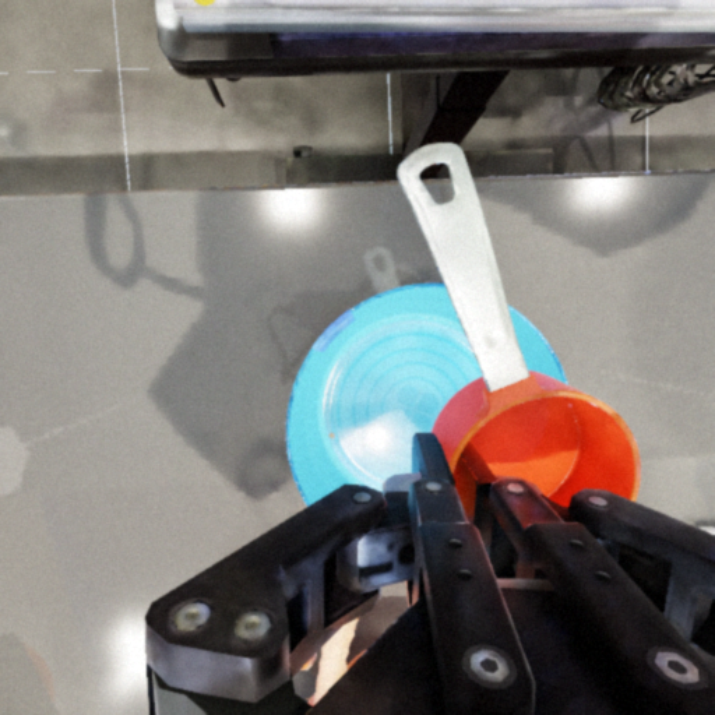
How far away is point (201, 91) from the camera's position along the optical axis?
3.598ft

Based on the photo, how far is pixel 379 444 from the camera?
9.55 inches

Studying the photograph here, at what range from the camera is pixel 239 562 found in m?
0.090

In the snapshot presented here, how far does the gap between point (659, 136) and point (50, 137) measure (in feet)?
4.589

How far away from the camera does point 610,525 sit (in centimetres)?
10.9

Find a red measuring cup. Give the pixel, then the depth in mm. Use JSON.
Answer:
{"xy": [559, 448], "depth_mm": 180}

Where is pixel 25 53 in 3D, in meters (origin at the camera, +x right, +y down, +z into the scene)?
(-0.734, -0.672, 1.077)

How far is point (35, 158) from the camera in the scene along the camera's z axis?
109.6 centimetres

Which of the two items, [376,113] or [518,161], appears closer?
[518,161]

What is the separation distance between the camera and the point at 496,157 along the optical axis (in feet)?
3.391

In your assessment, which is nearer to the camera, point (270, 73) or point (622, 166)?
point (270, 73)

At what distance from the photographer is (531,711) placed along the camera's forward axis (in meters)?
0.062

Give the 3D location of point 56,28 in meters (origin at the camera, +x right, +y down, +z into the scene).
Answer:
(-0.665, -0.726, 1.075)

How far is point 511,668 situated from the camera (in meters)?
0.064

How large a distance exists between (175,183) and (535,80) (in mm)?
861

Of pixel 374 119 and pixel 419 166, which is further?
pixel 374 119

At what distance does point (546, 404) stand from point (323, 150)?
3.518ft

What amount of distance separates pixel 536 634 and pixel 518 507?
3.6 centimetres
